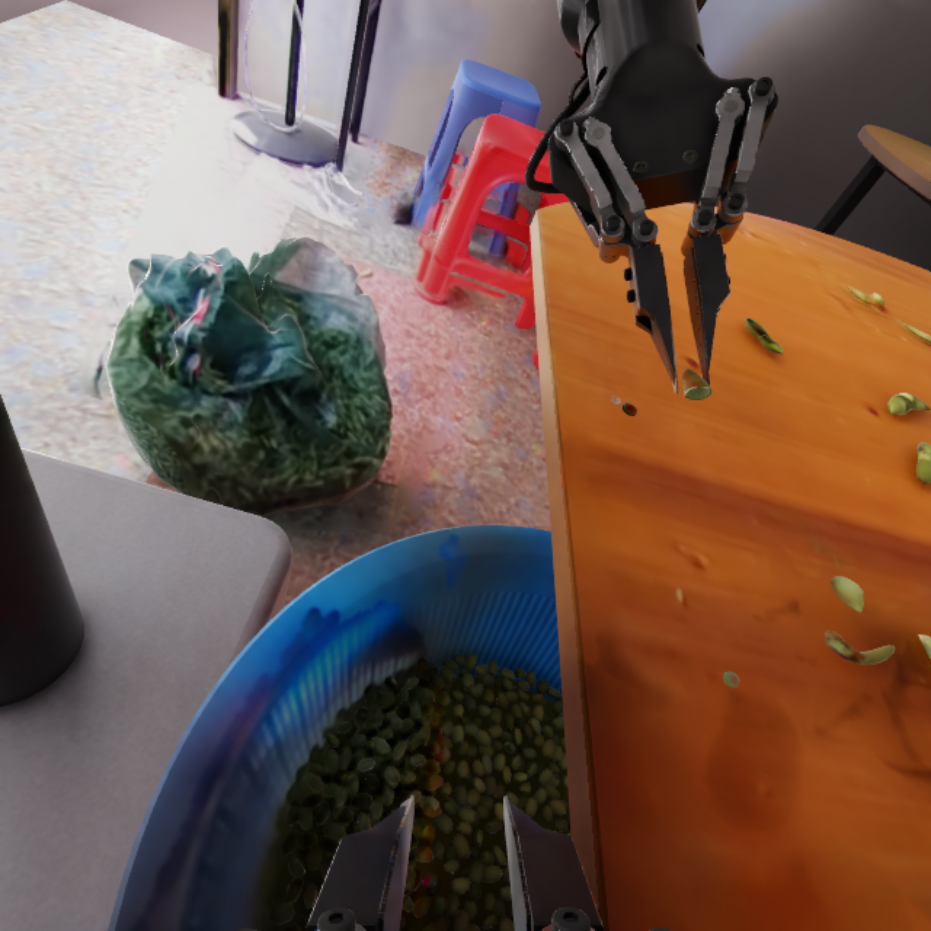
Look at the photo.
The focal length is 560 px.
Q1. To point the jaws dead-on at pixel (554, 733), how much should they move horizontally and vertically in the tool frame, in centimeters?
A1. 7.2 centimetres to the right, 8.8 centimetres down

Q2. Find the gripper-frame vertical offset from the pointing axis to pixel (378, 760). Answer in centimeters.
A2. 8.5 centimetres down

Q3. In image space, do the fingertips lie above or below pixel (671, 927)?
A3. Above

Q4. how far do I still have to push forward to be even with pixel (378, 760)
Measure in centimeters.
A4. About 24.7 centimetres

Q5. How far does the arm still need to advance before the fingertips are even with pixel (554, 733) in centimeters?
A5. About 30.7 centimetres

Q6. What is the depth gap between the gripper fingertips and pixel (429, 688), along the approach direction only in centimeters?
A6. About 28.5 centimetres

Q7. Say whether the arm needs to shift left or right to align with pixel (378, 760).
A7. Left

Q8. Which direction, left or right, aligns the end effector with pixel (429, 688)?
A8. Left

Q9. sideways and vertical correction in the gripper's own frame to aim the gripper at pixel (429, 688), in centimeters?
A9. 2.5 centimetres to the left, 4.8 centimetres down

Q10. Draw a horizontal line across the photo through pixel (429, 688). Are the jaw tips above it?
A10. No

